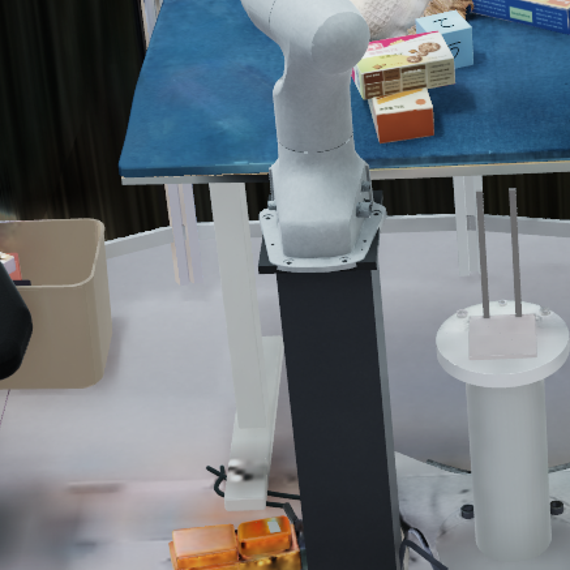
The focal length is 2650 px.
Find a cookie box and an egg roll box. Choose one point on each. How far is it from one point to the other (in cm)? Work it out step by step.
Cookie box: at (419, 59), depth ≈ 412.8 cm
Egg roll box: at (401, 115), depth ≈ 408.6 cm
Gap across the image ≈ 9.4 cm
Depth gap = 412.8 − 408.6 = 4.2 cm
Distance = √(gap across the image² + depth gap²) = √(9.4² + 4.2²) = 10.3 cm
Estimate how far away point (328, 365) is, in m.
3.98
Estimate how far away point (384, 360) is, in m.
4.07
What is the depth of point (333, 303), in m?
3.92
